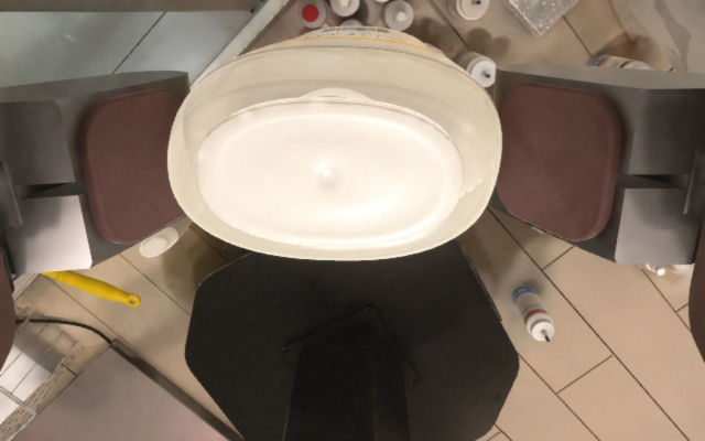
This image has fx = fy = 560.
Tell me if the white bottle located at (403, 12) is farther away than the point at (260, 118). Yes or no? Yes.
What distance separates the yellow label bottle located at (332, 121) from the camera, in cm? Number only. 9.2
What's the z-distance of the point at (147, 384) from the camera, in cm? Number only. 127.1
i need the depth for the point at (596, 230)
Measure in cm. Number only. 10.7
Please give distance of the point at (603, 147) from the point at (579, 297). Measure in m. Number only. 1.208
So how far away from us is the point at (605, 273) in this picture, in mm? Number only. 1188
